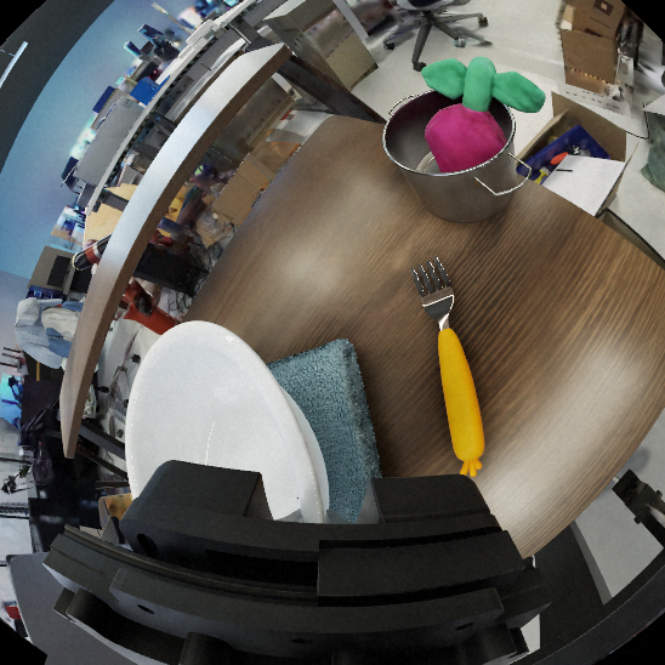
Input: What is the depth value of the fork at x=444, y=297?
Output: 206 mm
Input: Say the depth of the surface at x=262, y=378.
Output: 134 mm
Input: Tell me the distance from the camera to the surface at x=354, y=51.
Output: 1182 mm
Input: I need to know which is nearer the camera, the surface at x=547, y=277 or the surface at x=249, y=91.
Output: The surface at x=547, y=277
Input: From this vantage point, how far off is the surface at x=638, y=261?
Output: 132 mm
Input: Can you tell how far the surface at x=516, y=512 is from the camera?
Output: 151 mm
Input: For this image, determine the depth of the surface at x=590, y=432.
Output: 137 mm
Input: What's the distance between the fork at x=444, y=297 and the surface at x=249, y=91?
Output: 255 mm
